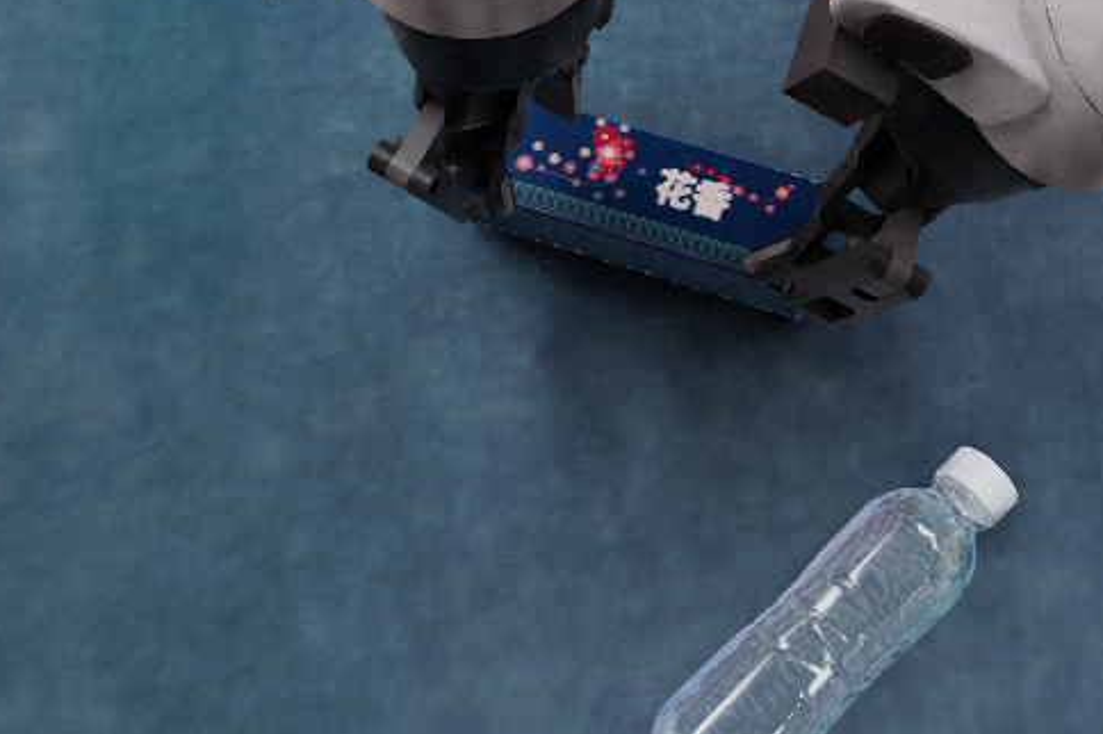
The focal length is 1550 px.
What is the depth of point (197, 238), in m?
0.72
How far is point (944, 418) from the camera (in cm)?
68.8
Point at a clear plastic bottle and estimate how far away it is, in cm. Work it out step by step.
Position in the image: (757, 680)
Endpoints: (785, 592), (872, 680)
Span in pixels = sqrt((872 - 785)**2 + (680 - 592)**2) = 124 px
Real span ~ 4.8 cm
Depth = focal length * real span / span in pixels = 1550 * 4.8 / 124 = 60.0 cm
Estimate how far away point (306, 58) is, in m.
0.75
